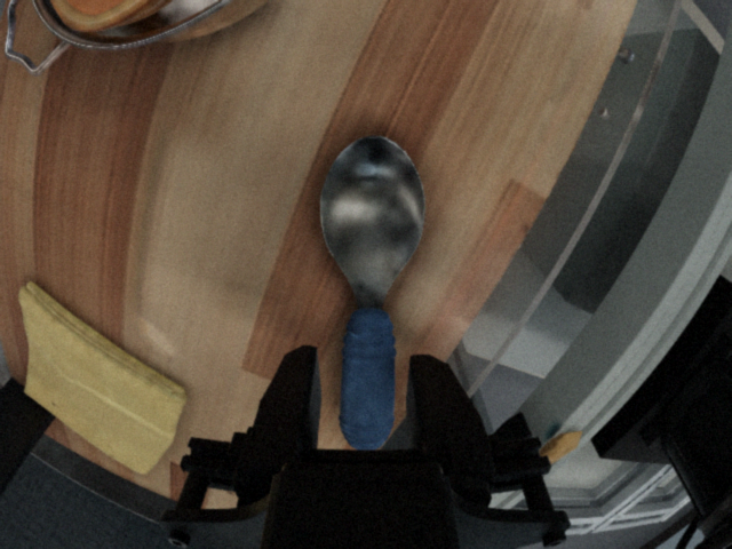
how much sideways and how much vertical for the gripper to target the yellow folded cloth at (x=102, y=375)
(in centimeters) A rough figure will do. Left 13 cm / down 2 cm
how much sideways and how much vertical for the gripper to target the point at (x=350, y=28)
(in centimeters) A rough figure will do. Left 0 cm / up 11 cm
how much sideways and how much vertical for the gripper to target the spoon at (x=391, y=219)
(in centimeters) A rough figure will do. Right 1 cm / up 5 cm
